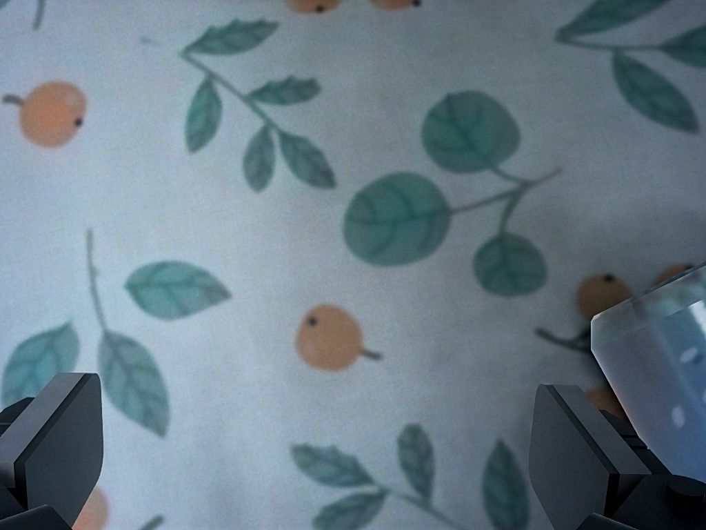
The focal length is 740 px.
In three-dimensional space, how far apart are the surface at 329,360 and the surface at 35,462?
13.5 cm
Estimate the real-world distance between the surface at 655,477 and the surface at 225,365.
15.9 cm
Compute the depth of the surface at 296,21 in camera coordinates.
26.2 cm
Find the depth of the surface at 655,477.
10.8 cm
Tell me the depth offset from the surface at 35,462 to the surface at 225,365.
13.1 cm
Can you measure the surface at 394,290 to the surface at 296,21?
10.2 cm
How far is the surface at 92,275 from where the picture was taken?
25.1 cm
